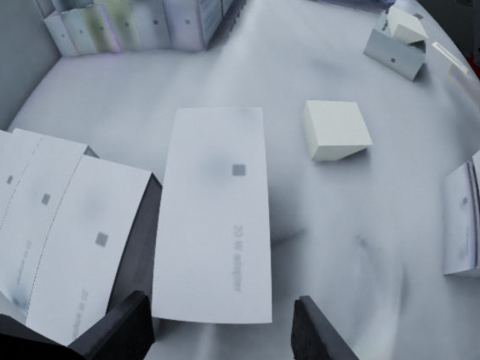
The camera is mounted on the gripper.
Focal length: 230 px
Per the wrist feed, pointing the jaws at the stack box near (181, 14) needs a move up.
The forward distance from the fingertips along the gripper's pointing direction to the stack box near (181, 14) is 5 in.
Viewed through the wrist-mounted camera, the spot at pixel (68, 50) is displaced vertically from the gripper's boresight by 10 in up.
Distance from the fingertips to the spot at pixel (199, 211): 2 in.
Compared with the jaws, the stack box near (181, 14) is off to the left.
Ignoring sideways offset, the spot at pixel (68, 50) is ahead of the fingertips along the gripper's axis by 7 in.
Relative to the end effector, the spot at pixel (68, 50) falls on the left.
